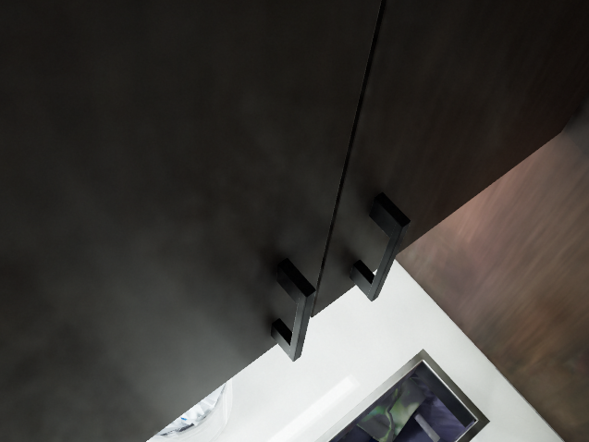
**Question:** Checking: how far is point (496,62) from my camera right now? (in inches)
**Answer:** 21

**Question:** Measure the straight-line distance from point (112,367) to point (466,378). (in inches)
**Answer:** 39

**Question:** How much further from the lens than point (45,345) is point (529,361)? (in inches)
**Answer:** 33

